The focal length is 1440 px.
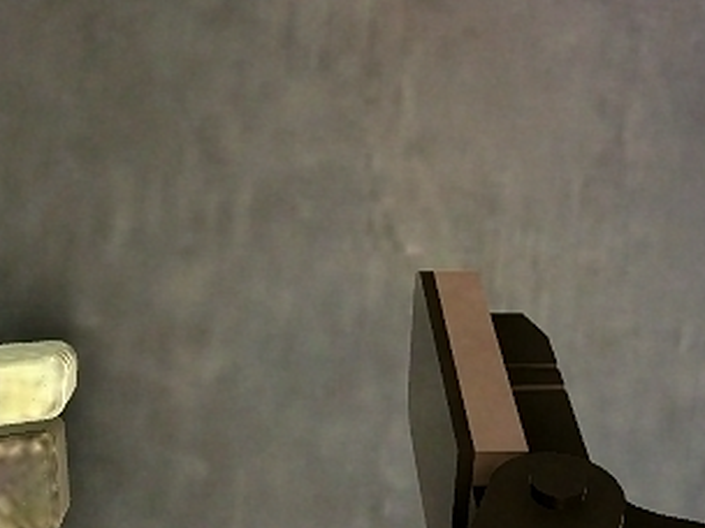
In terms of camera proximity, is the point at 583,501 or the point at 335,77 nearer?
the point at 583,501

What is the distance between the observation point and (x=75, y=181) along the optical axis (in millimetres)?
289

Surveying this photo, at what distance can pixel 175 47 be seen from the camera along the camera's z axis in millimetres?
288

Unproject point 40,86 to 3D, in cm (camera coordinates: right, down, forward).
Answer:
(-6.2, -3.6, 28.6)

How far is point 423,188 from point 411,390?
125 millimetres

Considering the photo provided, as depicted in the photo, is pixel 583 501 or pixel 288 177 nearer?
pixel 583 501

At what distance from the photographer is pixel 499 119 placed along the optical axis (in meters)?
0.29

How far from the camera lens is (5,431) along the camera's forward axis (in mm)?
279

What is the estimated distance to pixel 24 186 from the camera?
288mm

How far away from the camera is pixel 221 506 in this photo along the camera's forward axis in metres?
0.30

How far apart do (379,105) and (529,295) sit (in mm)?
50

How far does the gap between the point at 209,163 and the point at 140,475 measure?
66 mm

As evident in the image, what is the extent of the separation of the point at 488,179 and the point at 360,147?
0.088 feet

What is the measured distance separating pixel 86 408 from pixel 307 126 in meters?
0.07

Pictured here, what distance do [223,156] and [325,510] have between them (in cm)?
7.7

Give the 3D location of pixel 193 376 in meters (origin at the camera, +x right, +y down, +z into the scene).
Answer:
(-0.033, 0.023, 0.295)

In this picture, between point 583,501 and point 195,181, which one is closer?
point 583,501

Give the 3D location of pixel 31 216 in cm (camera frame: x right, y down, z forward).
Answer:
(-6.5, -1.0, 28.9)

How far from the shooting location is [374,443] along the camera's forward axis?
0.30 m

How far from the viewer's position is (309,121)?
29.1cm

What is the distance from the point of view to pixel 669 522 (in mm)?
133
